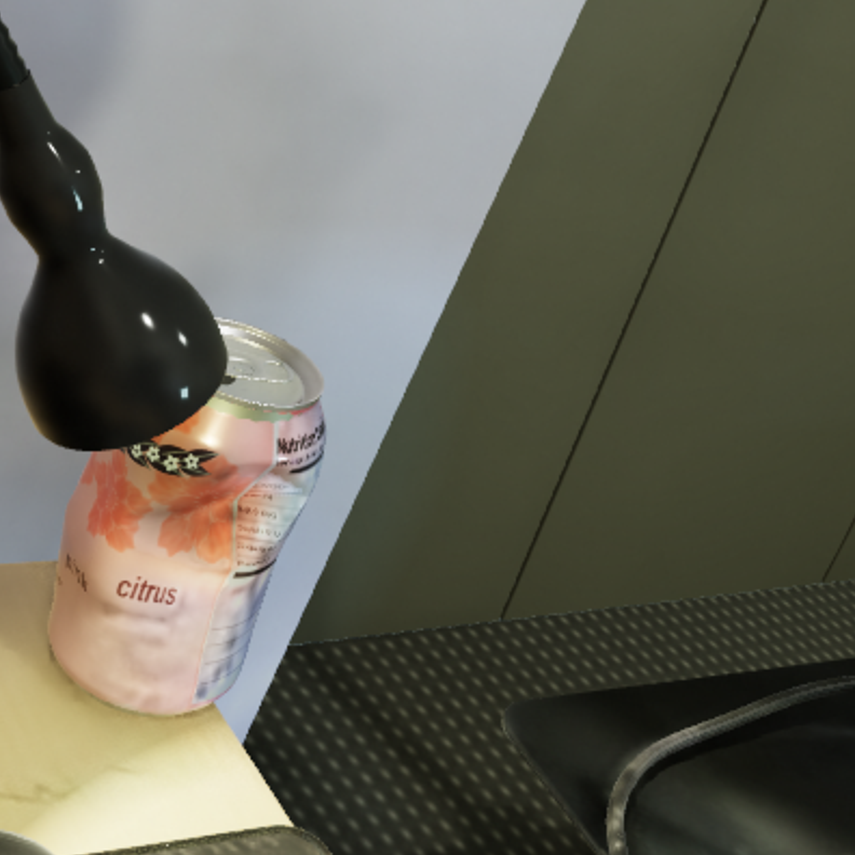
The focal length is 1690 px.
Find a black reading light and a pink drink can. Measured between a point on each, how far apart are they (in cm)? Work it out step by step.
Black reading light: pixel (91, 331), depth: about 25.2 cm
Pink drink can: pixel (165, 521), depth: about 51.9 cm
Offset across the image: about 6.7 cm
Depth offset = 51.9 - 25.2 = 26.7 cm
Distance = sqrt(offset across the image^2 + depth offset^2) = sqrt(6.7^2 + 26.7^2) = 27.5 cm
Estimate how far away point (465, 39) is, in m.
1.055
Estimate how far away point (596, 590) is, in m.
2.150
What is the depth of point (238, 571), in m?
0.527
